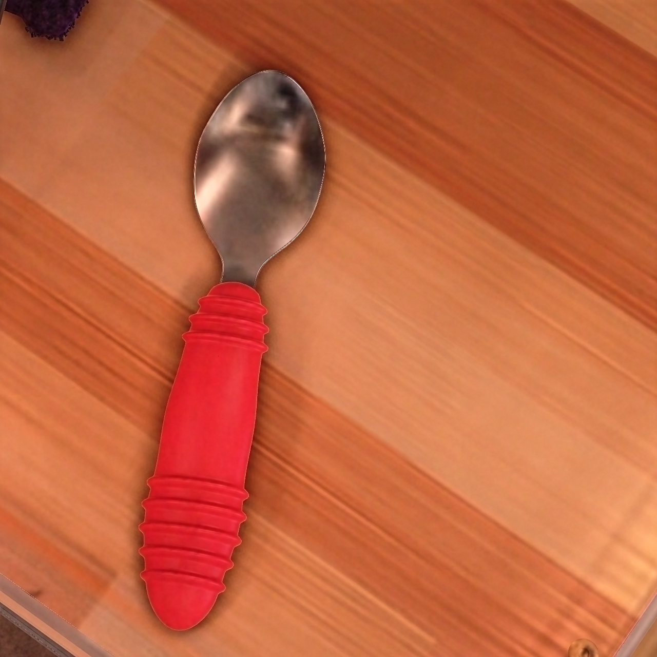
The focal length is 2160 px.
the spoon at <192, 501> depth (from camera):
19 inches
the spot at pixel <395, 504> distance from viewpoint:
20 inches
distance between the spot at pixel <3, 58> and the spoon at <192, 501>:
5 inches
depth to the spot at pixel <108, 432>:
20 inches
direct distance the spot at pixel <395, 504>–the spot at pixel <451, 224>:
3 inches
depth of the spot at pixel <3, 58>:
21 inches
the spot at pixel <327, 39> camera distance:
21 inches
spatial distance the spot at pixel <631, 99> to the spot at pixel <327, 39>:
3 inches
